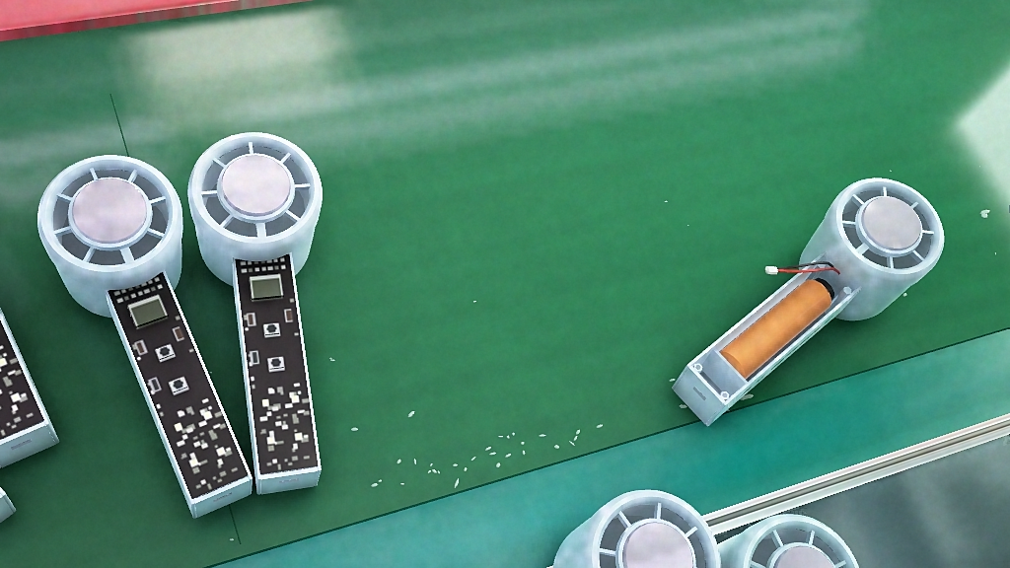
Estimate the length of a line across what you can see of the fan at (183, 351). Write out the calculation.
True size: about 15.4 cm
Edge pixels: (78, 161), (252, 477)
Size in pixels = sqrt((252 - 78)^2 + (477 - 161)^2) = 361 px
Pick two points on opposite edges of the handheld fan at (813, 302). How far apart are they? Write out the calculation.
True size: about 16.2 cm
Edge pixels: (698, 418), (921, 195)
Size in pixels = sqrt((921 - 698)^2 + (418 - 195)^2) = 315 px
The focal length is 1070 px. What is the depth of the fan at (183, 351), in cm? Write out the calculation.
Depth = focal length * true size / size in pixels = 1070 * 15.4 / 361 = 45.6 cm
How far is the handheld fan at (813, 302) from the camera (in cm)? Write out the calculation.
Depth = focal length * true size / size in pixels = 1070 * 16.2 / 315 = 55.0 cm
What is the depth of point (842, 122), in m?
0.64
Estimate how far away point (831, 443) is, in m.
0.53
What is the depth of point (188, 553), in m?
0.45
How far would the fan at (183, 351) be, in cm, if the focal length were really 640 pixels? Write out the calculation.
Depth = focal length * true size / size in pixels = 640 * 15.4 / 361 = 27.3 cm
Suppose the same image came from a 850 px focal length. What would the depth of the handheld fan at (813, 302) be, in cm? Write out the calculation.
Depth = focal length * true size / size in pixels = 850 * 16.2 / 315 = 43.7 cm
